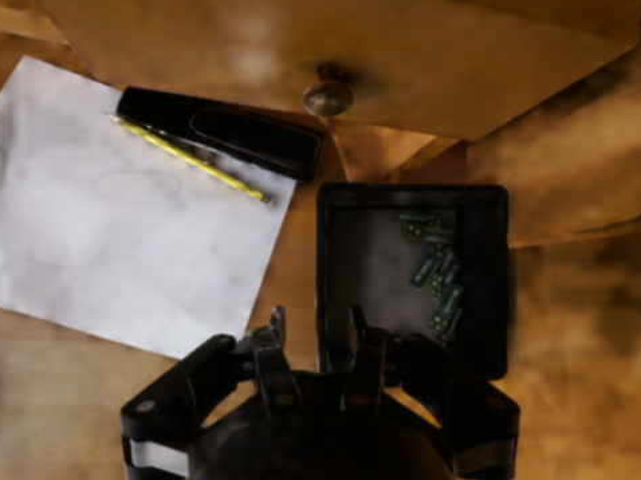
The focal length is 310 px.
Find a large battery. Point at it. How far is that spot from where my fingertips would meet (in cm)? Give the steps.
Where the fingertips would meet: pixel (317, 320), depth ≈ 20.6 cm
Large battery: pixel (435, 259), depth ≈ 29.7 cm
Forward = object depth - fingertip depth = 29.7 - 20.6 = 9.1 cm
Right of the fingertips ≈ 11.4 cm
Down from the fingertips ≈ -2.9 cm
Distance = sqrt(forward^2 + right^2 + down^2) = sqrt(9.1^2 + 11.4^2 + (-2.9)^2) = 14.9 cm
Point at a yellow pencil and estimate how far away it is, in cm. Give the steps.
Pixel: (177, 150)
Opposite edges: (103, 112), (275, 205)
Apparent size = sqrt((275 - 103)^2 + (205 - 112)^2) = 196 px
Real size ≈ 18.3 cm
Distance from the camera = focal length * real size / apparent size = 310 * 18.3 / 196 = 28.9 cm
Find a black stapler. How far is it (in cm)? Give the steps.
Pixel: (305, 144)
Opposite edges: (122, 93), (319, 159)
Apparent size = sqrt((319 - 122)^2 + (159 - 93)^2) = 208 px
Real size ≈ 19.2 cm
Distance from the camera = focal length * real size / apparent size = 310 * 19.2 / 208 = 28.6 cm
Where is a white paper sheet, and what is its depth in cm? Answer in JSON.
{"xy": [47, 188], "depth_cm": 27.5}
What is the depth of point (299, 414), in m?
0.07
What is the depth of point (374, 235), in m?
0.30
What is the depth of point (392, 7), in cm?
9.9
